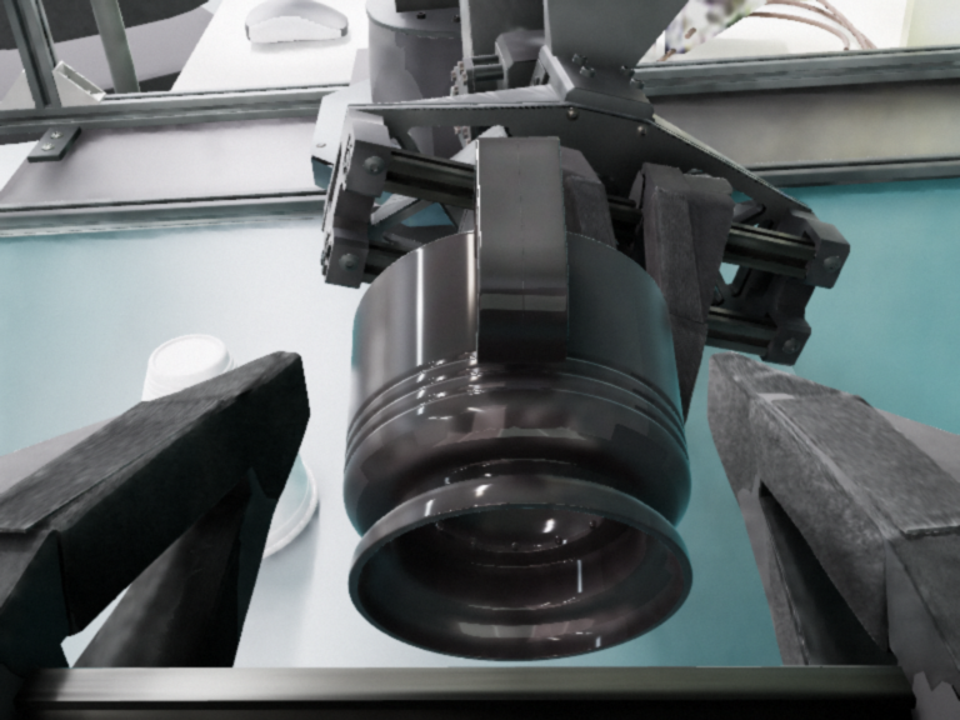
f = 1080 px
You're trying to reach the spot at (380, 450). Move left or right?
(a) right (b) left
b
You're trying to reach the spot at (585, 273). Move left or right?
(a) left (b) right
b
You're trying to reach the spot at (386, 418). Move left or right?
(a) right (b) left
b
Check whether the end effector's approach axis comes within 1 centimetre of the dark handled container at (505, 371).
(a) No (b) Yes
a
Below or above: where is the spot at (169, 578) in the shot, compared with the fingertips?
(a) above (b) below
b
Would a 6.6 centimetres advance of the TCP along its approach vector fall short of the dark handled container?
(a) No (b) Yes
a
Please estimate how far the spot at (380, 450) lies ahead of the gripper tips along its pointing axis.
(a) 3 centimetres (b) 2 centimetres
a
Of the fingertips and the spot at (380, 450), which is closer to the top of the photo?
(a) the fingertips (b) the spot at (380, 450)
a
